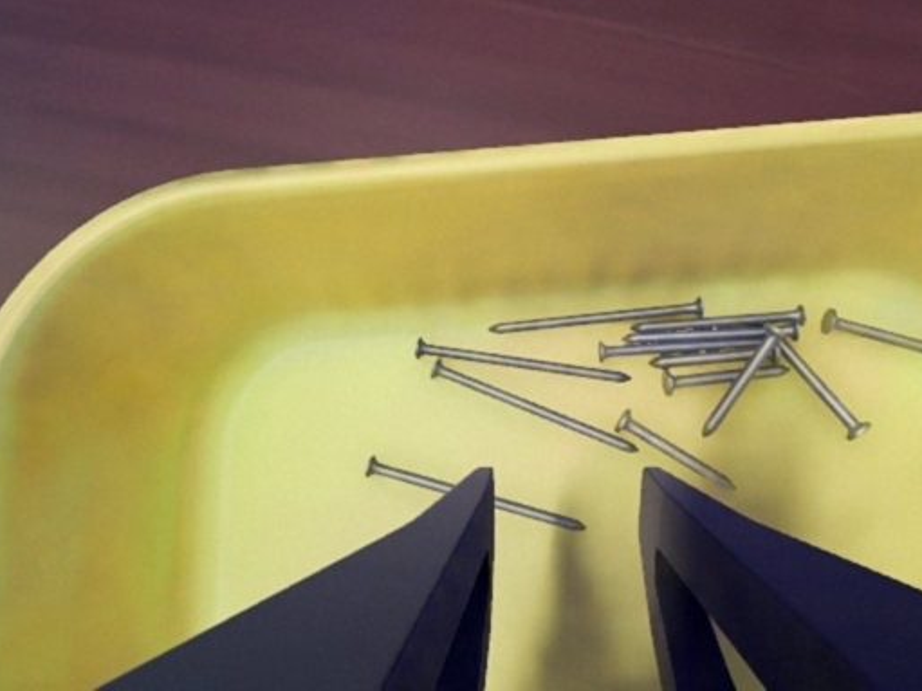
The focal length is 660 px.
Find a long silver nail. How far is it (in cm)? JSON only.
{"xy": [451, 354], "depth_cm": 18.6}
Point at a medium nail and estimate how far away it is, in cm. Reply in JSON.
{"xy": [753, 341], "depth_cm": 18.5}
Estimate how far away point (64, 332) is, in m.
0.140
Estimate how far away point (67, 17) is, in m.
0.230
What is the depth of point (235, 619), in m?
0.052
